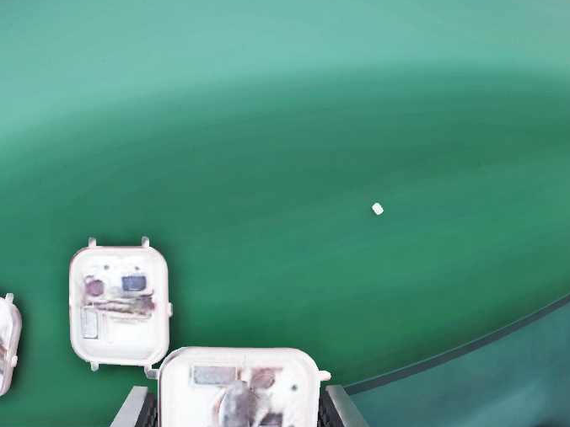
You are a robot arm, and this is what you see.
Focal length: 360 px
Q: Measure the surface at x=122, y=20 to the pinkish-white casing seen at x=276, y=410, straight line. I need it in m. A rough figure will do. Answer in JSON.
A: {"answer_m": 0.18}
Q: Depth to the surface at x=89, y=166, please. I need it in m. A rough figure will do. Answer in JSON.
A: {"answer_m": 0.14}
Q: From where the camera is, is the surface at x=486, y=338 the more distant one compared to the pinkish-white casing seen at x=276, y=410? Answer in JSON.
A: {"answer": true}
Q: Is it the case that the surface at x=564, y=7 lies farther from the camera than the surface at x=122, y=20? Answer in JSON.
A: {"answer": true}
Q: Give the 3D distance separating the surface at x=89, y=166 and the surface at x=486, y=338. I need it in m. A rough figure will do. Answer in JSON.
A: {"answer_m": 0.20}
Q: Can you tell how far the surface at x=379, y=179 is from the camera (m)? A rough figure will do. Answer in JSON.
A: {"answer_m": 0.16}
